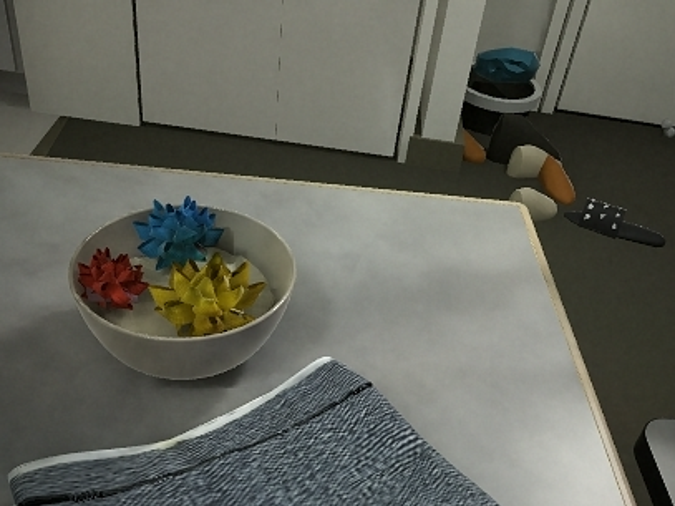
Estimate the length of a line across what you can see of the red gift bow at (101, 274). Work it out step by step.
Actual size ≈ 4.5 cm
Edge pixels: (78, 264), (142, 293)
Size in pixels = sqrt((142 - 78)^2 + (293 - 264)^2) = 70 px
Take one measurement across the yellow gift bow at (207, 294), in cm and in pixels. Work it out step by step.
Actual size ≈ 7.4 cm
Edge pixels: (157, 304), (266, 283)
Size in pixels = sqrt((266 - 157)^2 + (304 - 283)^2) = 111 px
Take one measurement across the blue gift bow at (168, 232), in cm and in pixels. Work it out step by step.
Actual size ≈ 5.2 cm
Edge pixels: (139, 237), (212, 226)
Size in pixels = sqrt((212 - 139)^2 + (237 - 226)^2) = 74 px
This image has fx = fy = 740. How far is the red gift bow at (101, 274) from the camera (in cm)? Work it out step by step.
Depth = focal length * actual size / size in pixels = 740 * 4.5 / 70 = 47.6 cm
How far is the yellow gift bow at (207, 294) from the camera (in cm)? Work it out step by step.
Depth = focal length * actual size / size in pixels = 740 * 7.4 / 111 = 49.3 cm
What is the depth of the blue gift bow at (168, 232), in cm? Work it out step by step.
Depth = focal length * actual size / size in pixels = 740 * 5.2 / 74 = 52.0 cm
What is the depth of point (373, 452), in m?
0.472
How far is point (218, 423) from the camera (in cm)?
48.7
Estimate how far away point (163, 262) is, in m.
0.545
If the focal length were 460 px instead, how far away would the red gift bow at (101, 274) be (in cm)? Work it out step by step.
Depth = focal length * actual size / size in pixels = 460 * 4.5 / 70 = 29.6 cm
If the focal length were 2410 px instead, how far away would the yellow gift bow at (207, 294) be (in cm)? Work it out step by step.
Depth = focal length * actual size / size in pixels = 2410 * 7.4 / 111 = 160.7 cm
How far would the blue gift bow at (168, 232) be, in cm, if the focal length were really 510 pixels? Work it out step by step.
Depth = focal length * actual size / size in pixels = 510 * 5.2 / 74 = 35.8 cm
